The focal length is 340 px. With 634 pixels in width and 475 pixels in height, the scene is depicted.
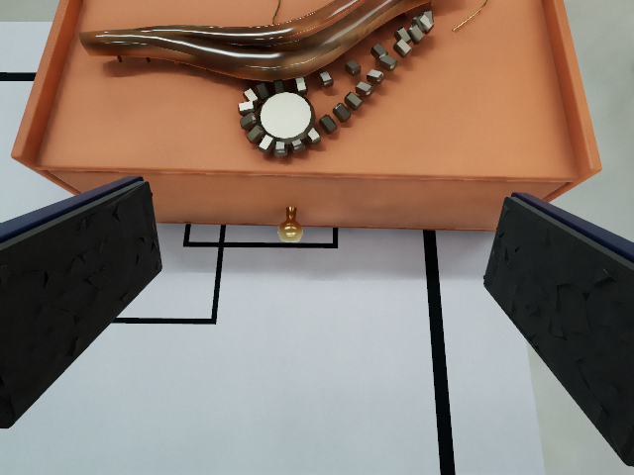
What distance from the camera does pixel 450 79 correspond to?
0.536ft

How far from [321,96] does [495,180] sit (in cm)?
8.8

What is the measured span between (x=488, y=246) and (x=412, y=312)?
6.6 cm

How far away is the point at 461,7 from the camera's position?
0.176 m

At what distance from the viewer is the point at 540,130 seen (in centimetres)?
15.5

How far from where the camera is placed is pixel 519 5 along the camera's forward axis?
0.578 ft

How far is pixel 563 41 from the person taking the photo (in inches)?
6.30

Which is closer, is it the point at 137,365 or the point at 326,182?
the point at 326,182

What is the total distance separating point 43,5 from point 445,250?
1789 millimetres

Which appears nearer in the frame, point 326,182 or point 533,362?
point 326,182

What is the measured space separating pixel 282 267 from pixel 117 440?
13.0 cm

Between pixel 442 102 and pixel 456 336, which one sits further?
pixel 456 336

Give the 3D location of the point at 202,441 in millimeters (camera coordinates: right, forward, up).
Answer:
(-62, 188, -112)

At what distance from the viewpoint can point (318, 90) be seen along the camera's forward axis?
0.162 m

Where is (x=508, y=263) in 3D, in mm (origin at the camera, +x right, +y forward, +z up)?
(45, 80, -6)

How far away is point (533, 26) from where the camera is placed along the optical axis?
0.172 metres

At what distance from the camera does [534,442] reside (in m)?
0.187
